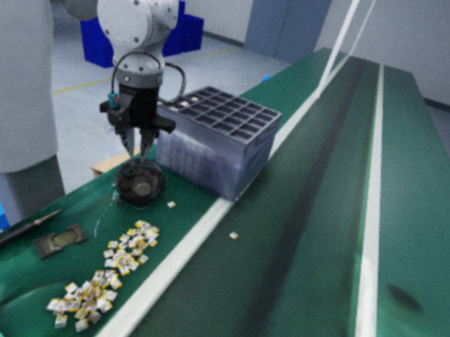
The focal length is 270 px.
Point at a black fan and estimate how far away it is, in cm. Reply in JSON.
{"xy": [138, 190], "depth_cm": 66.5}
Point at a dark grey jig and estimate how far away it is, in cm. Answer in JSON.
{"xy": [51, 246], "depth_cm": 57.0}
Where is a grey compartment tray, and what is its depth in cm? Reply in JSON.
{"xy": [226, 121], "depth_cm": 79.9}
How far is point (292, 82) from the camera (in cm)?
194.9
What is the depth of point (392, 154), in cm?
129.5
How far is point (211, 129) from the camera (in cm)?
71.0
